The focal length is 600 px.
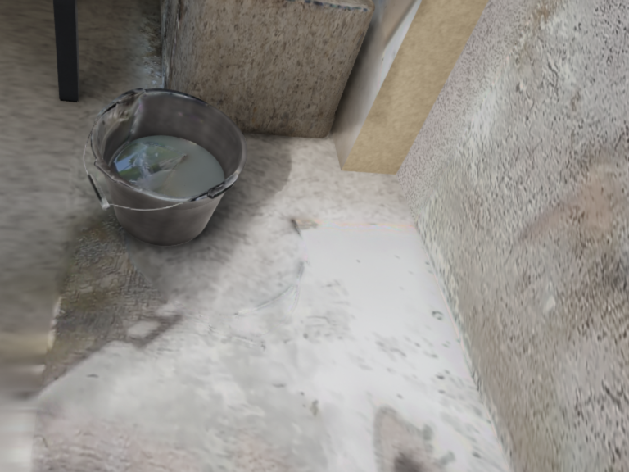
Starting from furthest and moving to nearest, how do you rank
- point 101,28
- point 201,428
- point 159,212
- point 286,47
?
point 101,28
point 286,47
point 159,212
point 201,428

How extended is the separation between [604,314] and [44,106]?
4.117 ft

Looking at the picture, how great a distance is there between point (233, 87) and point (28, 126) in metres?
0.470

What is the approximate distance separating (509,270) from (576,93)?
349 mm

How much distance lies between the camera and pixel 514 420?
1.146 m

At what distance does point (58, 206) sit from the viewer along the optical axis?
4.088 ft

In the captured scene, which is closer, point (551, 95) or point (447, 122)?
point (551, 95)

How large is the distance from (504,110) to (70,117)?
974 millimetres

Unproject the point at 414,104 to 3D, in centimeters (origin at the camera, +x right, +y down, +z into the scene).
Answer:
(23.5, -31.0, 141.4)

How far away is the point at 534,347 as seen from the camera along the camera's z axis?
3.596 feet

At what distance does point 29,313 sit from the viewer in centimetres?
108.8

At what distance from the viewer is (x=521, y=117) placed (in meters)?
1.132

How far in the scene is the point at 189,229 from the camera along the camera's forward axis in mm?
1223

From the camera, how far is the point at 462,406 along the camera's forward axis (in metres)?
1.219

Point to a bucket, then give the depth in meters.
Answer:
(146, 133), 1.272 meters

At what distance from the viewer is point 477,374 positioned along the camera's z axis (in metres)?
1.259

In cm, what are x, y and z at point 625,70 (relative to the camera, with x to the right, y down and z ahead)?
(47.2, -25.2, 91.1)

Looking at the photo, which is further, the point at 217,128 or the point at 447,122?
the point at 447,122
